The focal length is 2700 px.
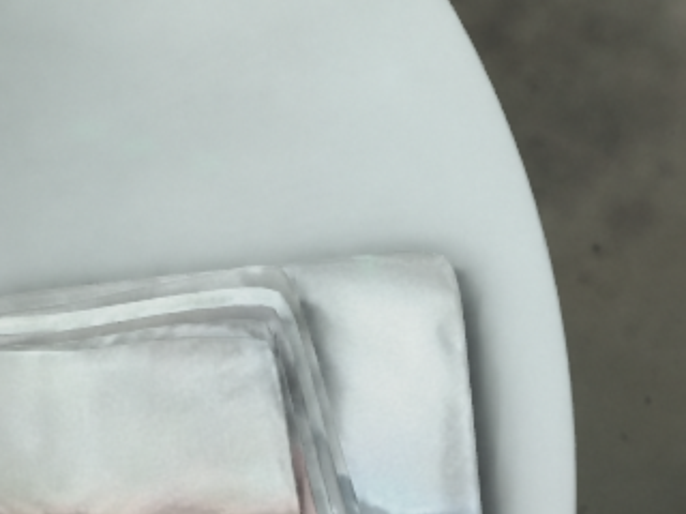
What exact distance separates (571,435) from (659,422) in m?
0.757

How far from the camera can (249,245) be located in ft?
3.644

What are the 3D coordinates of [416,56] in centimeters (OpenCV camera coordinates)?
(3.1, -8.4, 114.0)

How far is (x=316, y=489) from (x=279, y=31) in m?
0.215

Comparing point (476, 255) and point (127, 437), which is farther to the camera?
point (476, 255)

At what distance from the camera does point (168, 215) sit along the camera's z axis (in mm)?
1117

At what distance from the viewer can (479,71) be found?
1.136 m

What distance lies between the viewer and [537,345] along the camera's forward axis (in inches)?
42.92

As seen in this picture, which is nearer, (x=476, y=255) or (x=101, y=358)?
(x=101, y=358)

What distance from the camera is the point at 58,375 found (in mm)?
1037

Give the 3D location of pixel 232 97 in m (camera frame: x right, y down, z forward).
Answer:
(-0.046, -0.067, 1.135)

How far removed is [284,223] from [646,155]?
82.0 centimetres

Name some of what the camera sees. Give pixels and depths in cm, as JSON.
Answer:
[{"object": "white striped towel", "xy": [382, 339], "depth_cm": 107.0}, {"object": "folded towel", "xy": [157, 420], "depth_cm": 102.7}]

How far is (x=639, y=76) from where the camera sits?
6.297 ft

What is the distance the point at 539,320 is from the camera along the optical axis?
1094 mm

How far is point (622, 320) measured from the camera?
1.851 meters

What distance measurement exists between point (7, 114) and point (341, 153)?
0.461ft
